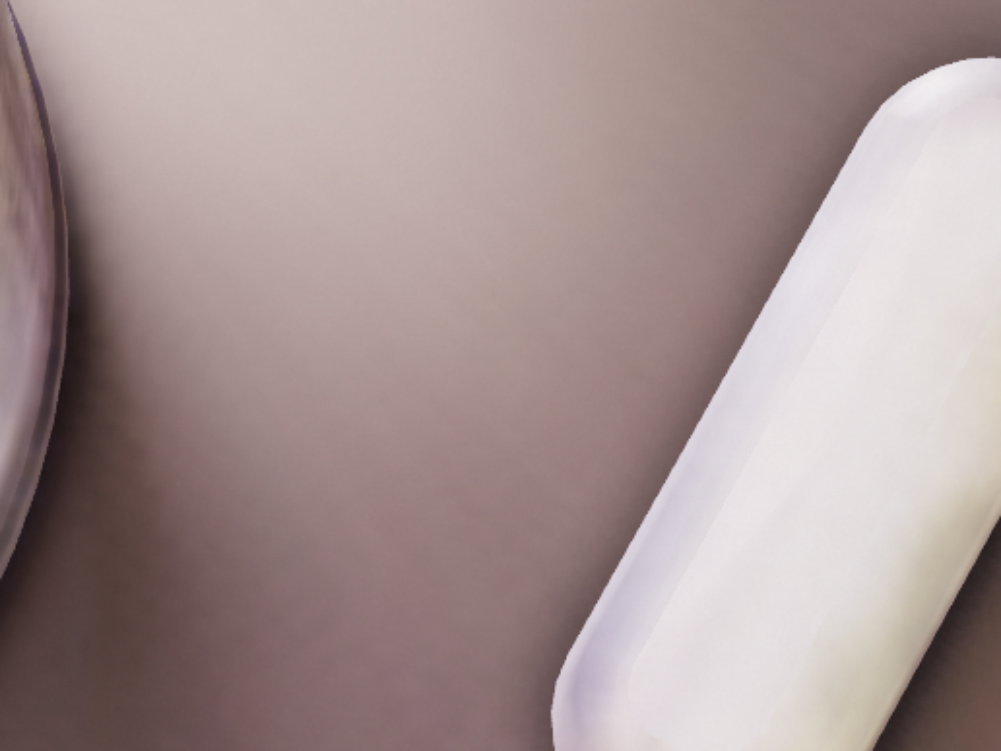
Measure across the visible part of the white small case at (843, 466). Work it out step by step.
Real span ≈ 2.3 cm
Edges: (714, 394), (984, 545)
Span in pixels = sqrt((984 - 714)^2 + (545 - 394)^2) = 309 px
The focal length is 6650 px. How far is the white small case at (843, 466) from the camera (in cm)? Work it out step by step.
Distance = focal length * real span / span in pixels = 6650 * 2.3 / 309 = 49.5 cm
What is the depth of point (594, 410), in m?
0.52
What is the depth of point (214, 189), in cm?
52.8
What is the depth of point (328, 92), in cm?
53.0
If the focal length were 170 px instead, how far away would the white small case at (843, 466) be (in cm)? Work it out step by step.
Distance = focal length * real span / span in pixels = 170 * 2.3 / 309 = 1.3 cm
